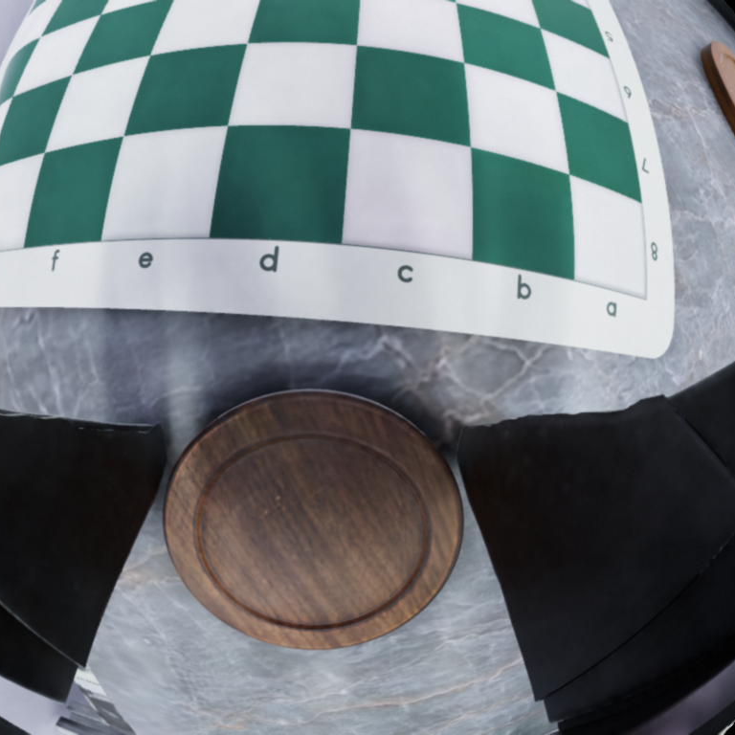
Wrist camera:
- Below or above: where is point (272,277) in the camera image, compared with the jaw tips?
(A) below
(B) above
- B
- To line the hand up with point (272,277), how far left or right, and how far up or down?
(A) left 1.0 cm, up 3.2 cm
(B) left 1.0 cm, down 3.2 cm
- A
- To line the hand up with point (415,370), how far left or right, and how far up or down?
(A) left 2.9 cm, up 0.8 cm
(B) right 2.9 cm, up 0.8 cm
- B
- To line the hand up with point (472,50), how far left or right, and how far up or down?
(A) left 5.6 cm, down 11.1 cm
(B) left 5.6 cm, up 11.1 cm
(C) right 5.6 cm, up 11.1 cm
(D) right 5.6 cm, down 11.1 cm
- C
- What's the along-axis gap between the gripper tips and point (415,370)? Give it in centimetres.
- 1.1 cm
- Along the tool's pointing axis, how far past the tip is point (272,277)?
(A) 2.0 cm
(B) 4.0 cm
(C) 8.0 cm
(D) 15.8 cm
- A
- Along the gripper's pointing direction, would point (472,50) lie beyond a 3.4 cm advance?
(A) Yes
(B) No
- A
